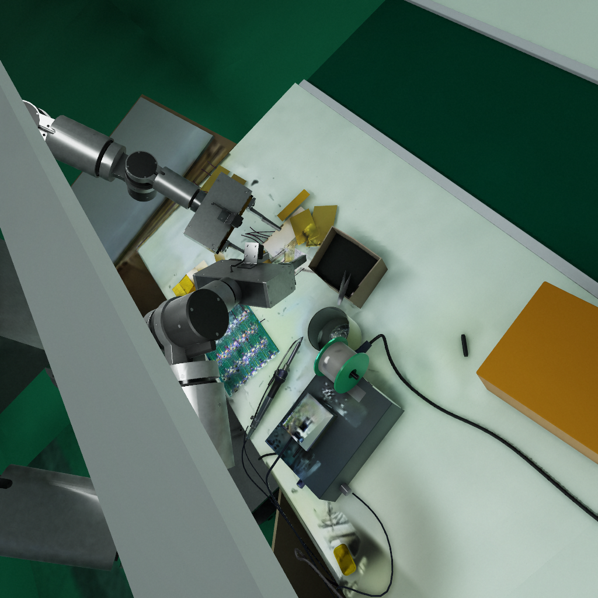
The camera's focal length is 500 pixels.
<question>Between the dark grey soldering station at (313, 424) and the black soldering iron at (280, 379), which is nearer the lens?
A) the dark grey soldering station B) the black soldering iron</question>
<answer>A</answer>
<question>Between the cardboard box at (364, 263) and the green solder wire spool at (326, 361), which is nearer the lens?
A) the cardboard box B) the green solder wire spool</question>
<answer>B</answer>
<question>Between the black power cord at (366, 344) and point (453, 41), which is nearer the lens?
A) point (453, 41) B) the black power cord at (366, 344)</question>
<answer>B</answer>
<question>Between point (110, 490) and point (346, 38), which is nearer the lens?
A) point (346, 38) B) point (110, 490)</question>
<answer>B</answer>
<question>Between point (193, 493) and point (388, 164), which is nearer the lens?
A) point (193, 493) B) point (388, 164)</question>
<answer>A</answer>
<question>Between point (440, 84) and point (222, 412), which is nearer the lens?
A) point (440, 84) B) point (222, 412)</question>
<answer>B</answer>
